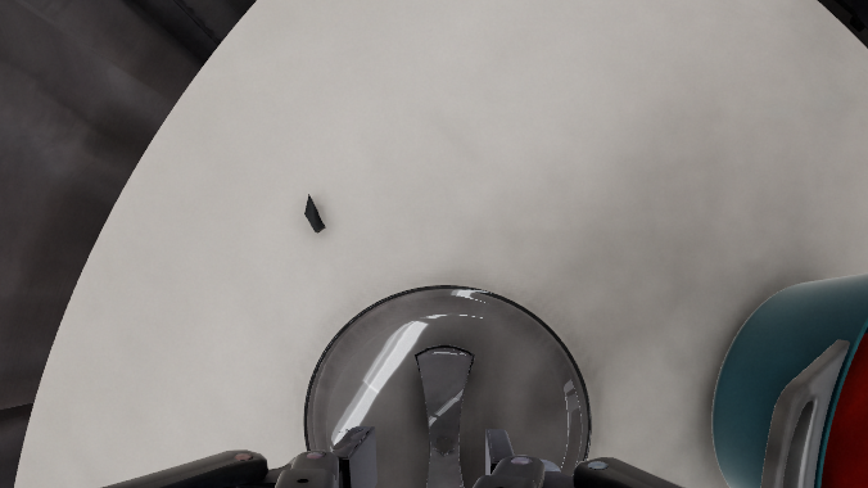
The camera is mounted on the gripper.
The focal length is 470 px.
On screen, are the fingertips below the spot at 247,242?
Yes.
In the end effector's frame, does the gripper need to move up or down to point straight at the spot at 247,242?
For pointing at the spot at 247,242, the required vertical shift in the tool frame is up.
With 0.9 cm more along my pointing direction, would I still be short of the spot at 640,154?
Yes
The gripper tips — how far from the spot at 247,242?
The spot at 247,242 lies roughly 11.3 cm from the fingertips.
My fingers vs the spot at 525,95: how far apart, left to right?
To line the gripper up with the spot at 525,95, it needs to move 3.7 cm to the right.
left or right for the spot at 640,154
With respect to the fingers, the spot at 640,154 is located on the right.
